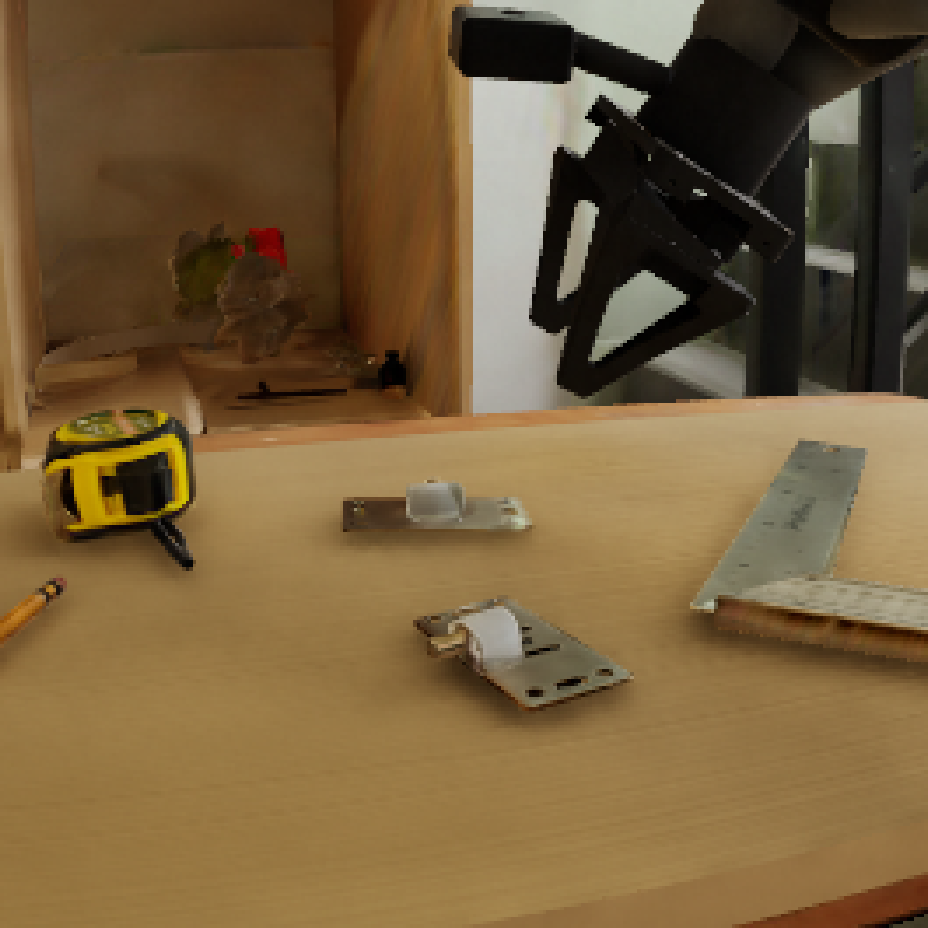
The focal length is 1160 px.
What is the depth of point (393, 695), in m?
0.341
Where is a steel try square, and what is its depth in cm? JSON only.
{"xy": [772, 544], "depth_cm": 43.9}
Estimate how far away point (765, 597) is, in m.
0.373
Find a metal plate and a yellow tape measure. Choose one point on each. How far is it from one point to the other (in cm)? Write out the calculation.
Metal plate: at (509, 646), depth ≈ 34.5 cm
Yellow tape measure: at (141, 488), depth ≈ 46.2 cm
Offset in the image plane ≈ 15.0 cm
Depth offset = 46.2 - 34.5 = 11.7 cm
Distance = sqrt(offset in the image plane^2 + depth offset^2) = sqrt(15.0^2 + 11.7^2) = 19.0 cm
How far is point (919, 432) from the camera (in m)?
0.625
